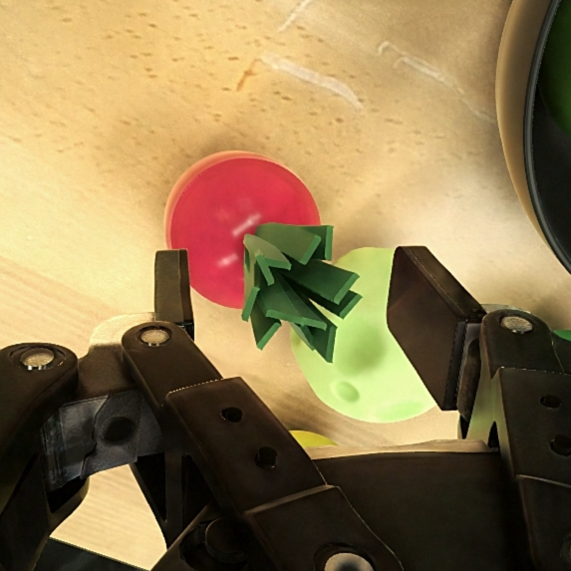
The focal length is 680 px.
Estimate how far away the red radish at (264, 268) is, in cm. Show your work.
Actual size ≈ 4.2 cm
Endpoints: (230, 307), (318, 211)
Apparent size = √((318 − 230)² + (307 − 211)²) = 130 px
Distance = focal length × actual size / apparent size = 680 × 4.2 / 130 = 22.0 cm
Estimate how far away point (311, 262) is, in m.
0.164
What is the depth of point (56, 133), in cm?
24.0
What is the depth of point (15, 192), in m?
0.248
